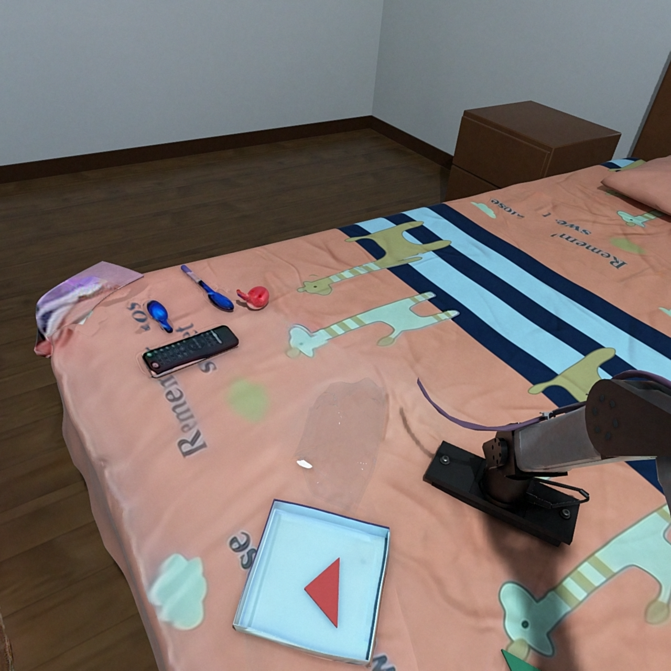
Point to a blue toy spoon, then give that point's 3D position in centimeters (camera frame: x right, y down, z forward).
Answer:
(218, 301), at (-23.7, -6.8, 108.3)

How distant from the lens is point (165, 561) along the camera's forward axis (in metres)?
0.70

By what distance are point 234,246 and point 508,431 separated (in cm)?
174.1

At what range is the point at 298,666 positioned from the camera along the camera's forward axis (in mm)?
608

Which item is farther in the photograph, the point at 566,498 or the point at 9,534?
the point at 9,534

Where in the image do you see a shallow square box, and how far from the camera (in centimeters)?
(285, 559), 69.4 centimeters

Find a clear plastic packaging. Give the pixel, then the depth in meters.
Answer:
(355,442), 0.823 meters

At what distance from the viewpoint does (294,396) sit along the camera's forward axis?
917 millimetres

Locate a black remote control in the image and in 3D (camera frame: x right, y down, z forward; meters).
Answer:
(215, 339), at (-0.224, 0.007, 1.001)

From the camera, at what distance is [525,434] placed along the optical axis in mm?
637

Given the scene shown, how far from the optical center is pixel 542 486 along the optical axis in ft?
2.55

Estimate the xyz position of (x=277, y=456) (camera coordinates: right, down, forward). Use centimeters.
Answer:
(-8.9, 18.5, 82.1)

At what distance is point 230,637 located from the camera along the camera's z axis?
626mm

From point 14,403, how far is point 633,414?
5.028ft

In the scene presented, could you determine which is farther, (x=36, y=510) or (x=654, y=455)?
(x=36, y=510)

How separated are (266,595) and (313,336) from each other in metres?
0.50

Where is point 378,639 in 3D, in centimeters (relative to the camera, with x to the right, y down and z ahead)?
(5.1, 36.1, 63.6)

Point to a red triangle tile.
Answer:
(323, 589)

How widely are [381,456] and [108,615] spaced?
0.68 metres

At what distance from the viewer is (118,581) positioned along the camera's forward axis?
3.639ft

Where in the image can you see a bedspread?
(307, 339)

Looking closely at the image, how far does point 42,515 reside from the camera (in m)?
1.21

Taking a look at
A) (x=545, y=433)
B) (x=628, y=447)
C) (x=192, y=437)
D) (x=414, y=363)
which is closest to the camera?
(x=628, y=447)
